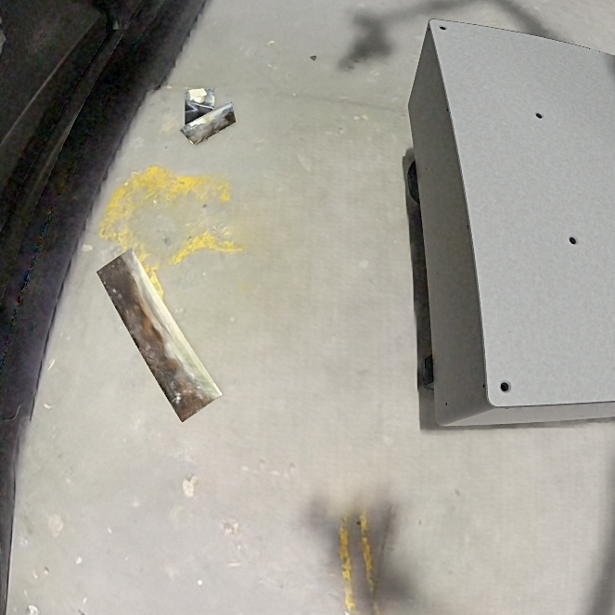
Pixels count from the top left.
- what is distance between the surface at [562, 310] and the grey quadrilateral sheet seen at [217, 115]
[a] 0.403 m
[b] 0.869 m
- b
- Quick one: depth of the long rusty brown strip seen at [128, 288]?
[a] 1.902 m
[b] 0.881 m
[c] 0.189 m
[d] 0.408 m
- b
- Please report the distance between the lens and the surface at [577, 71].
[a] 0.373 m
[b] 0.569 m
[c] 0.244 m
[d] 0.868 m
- b
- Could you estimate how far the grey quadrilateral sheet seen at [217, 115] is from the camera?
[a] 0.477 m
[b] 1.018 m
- b
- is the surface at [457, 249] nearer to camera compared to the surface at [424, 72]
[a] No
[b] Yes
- b
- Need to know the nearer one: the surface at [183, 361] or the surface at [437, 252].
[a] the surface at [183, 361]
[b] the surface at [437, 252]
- b
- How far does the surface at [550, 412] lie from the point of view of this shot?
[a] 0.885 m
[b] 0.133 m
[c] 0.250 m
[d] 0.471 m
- d
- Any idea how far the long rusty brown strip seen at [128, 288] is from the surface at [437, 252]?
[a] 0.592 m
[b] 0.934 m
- a
